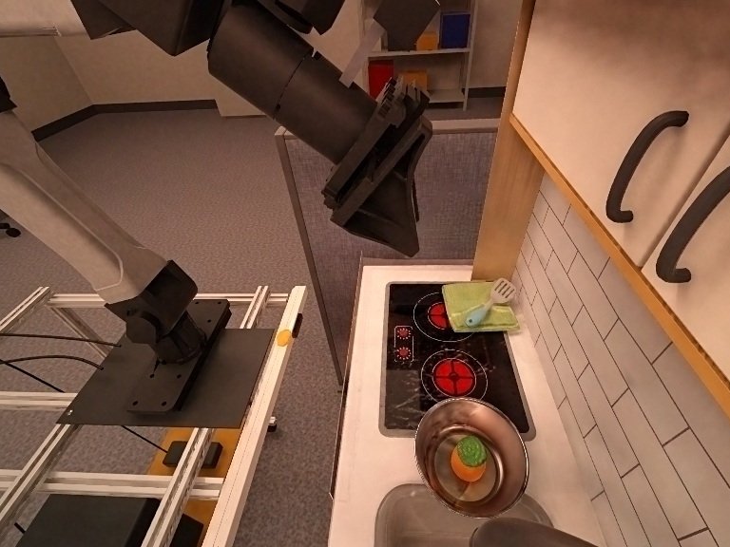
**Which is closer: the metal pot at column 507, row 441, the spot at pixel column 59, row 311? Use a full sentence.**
Weighing the metal pot at column 507, row 441 against the spot at pixel column 59, row 311 for camera distance, the nearer is the metal pot at column 507, row 441.

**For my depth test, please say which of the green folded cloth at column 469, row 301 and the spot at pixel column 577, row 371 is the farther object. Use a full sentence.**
Of the green folded cloth at column 469, row 301 and the spot at pixel column 577, row 371, the camera is farther from the green folded cloth at column 469, row 301.

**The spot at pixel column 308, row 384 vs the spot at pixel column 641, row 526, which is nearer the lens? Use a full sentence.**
In the depth comparison of the spot at pixel column 308, row 384 and the spot at pixel column 641, row 526, the closer one is the spot at pixel column 641, row 526.

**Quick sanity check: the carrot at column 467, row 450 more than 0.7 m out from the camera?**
no

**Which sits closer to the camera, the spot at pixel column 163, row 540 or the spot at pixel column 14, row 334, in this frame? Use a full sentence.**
Of the two, the spot at pixel column 163, row 540 and the spot at pixel column 14, row 334, the one nearest the camera is the spot at pixel column 163, row 540.

